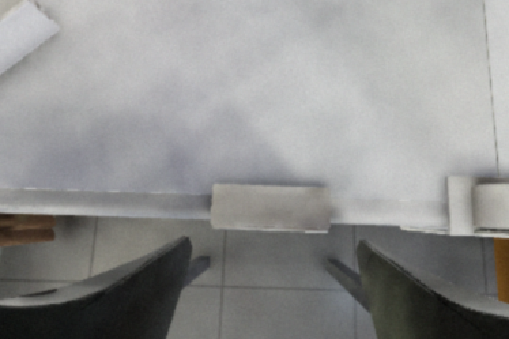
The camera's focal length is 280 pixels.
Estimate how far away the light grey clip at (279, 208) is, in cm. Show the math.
True size: about 6.0 cm
Edge pixels: (212, 206), (330, 210)
Apparent size = sqrt((330 - 212)^2 + (210 - 206)^2) = 118 px
Distance = focal length * true size / apparent size = 280 * 6.0 / 118 = 14.2 cm
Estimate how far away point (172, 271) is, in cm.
12.3
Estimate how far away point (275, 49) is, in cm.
16.4
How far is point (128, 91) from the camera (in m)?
0.159
